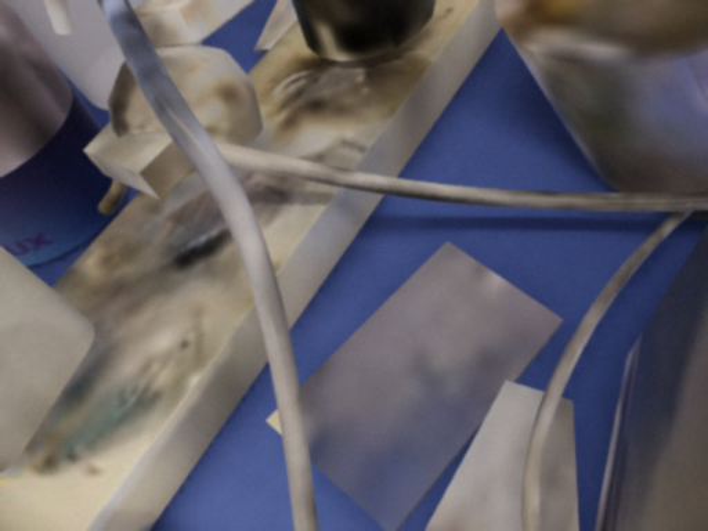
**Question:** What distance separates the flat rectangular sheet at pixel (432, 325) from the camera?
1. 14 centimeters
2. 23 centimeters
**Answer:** 1. 14 centimeters

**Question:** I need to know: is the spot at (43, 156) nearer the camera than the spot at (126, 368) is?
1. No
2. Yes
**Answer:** 1. No

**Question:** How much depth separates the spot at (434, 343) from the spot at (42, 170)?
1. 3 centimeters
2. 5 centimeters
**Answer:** 1. 3 centimeters

